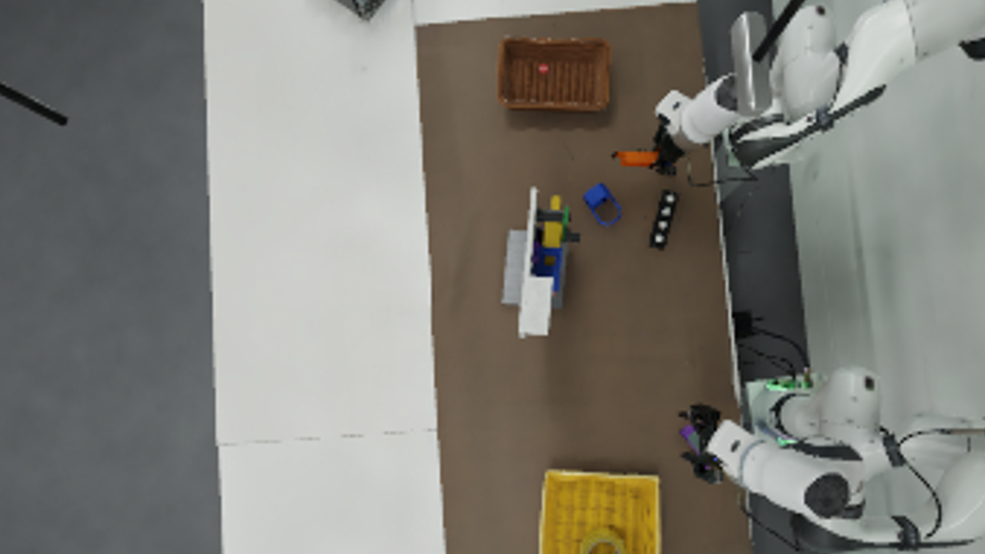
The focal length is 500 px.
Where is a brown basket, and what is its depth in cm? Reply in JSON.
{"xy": [578, 91], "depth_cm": 136.1}
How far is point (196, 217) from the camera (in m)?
2.143
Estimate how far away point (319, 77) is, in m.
1.393
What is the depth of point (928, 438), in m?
0.955
